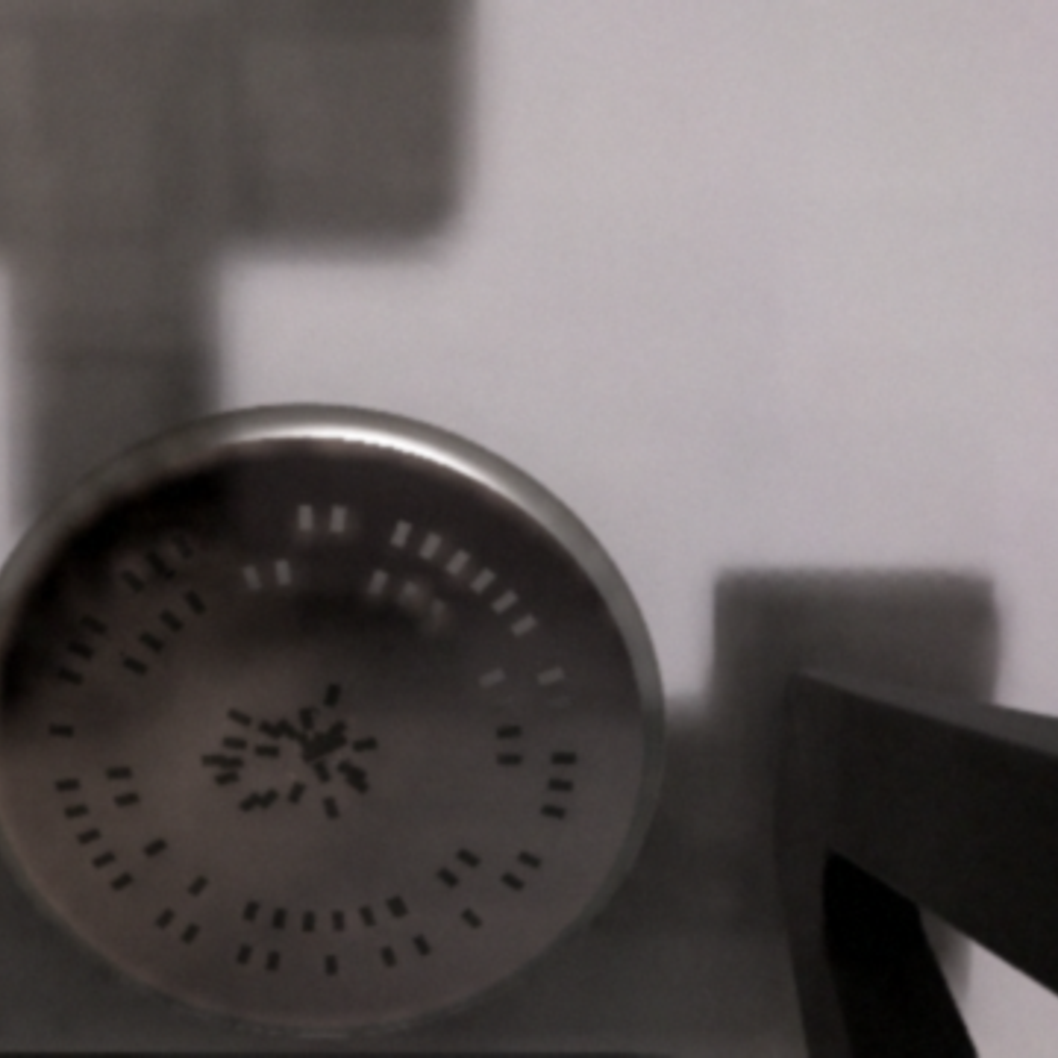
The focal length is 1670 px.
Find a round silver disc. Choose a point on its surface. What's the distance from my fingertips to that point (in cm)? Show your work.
Where the fingertips would meet: at (333, 757), depth ≈ 11.6 cm
Round silver disc: at (280, 659), depth ≈ 12.1 cm
Ahead = object depth − fingertip depth = 12.1 − 11.6 = 0.5 cm
Right of the fingertips ≈ -0.4 cm
Down from the fingertips ≈ -0.6 cm
Distance = √(ahead² + right² + down²) = √(0.5² + (-0.4)² + (-0.6)²) = 0.9 cm
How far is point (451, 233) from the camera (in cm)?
11.2
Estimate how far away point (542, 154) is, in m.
0.11
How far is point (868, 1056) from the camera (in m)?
0.10
